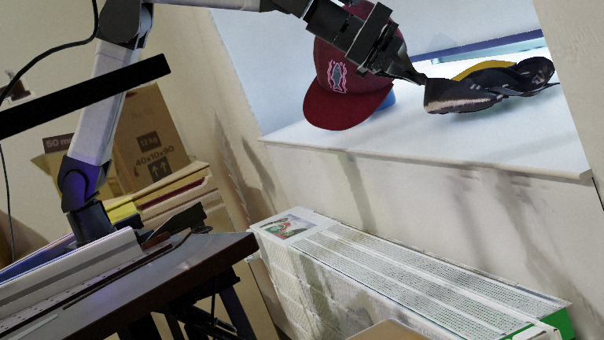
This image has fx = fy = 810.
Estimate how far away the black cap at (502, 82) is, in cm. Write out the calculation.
Actual size ≈ 18.5 cm
Edges: (424, 92), (551, 77)
Size in the image = sqrt((551 - 424)^2 + (92 - 77)^2) = 128 px
Distance = focal length * actual size / size in the image = 810 * 18.5 / 128 = 117.1 cm
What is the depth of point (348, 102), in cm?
157.9
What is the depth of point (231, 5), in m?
1.226
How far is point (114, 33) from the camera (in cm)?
122.6
